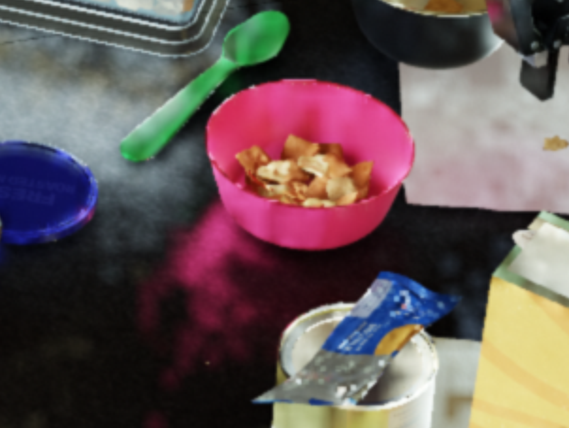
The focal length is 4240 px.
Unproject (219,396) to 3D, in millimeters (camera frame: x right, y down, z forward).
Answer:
(-35, 98, 2283)

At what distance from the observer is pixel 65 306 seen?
2.33m

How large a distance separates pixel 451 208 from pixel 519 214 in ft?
0.13

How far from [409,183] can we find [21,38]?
0.26 m

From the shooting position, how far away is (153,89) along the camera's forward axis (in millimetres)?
2494

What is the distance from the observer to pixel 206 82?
2486 mm

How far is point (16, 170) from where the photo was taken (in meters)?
2.41

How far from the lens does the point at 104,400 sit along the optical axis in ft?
7.46

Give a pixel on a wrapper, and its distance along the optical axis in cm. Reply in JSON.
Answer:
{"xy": [381, 338], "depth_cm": 221.7}

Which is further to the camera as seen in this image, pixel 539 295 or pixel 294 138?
pixel 294 138

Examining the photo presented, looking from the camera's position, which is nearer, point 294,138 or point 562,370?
point 562,370

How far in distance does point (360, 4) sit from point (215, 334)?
0.884 feet

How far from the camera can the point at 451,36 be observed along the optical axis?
2480 mm

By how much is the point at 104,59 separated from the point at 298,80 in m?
0.14

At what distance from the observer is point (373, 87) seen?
2.51m

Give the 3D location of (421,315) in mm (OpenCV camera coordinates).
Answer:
(72, 54, 2236)

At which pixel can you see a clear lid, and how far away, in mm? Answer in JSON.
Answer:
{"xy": [36, 12], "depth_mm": 2530}

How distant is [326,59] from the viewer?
253.2cm

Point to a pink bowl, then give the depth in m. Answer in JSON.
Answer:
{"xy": [283, 132], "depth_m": 2.445}
